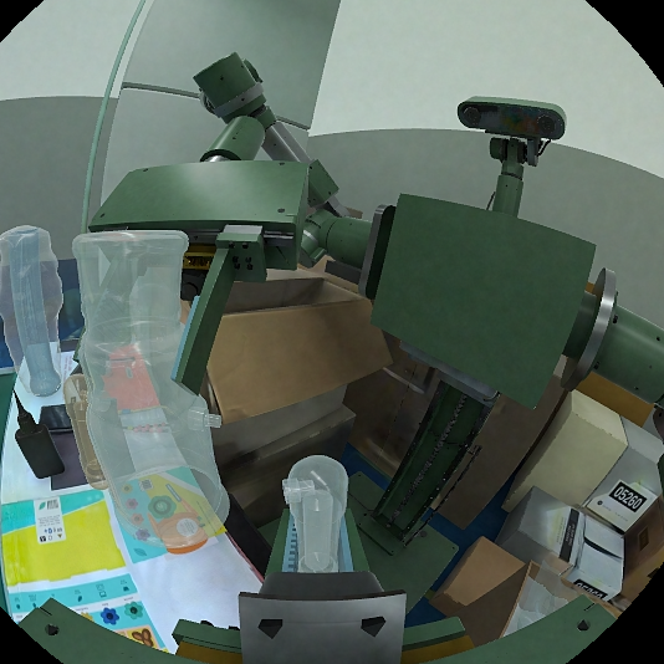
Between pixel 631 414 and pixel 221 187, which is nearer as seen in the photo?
pixel 221 187

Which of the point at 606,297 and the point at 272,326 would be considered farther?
the point at 272,326

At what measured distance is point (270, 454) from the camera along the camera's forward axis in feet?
2.30

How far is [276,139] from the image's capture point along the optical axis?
18.85 inches

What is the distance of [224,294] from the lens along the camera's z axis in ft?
0.51

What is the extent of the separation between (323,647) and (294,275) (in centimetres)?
87.5

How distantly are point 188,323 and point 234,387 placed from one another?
366 millimetres

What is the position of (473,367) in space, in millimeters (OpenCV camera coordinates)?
(177, 45, 335)

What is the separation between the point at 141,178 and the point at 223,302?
0.14 m

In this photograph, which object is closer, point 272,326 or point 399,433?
point 272,326

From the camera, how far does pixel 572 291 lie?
0.24 m

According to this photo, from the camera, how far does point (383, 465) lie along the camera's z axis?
4.591ft

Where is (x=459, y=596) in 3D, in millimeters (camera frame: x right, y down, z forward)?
(471, 939, 663)

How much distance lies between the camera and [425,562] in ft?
2.33

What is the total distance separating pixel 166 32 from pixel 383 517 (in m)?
1.61

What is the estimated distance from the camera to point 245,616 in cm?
3.0

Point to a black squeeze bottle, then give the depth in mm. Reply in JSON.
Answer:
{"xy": [34, 450], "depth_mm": 223}

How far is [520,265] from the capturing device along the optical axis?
10.89 inches
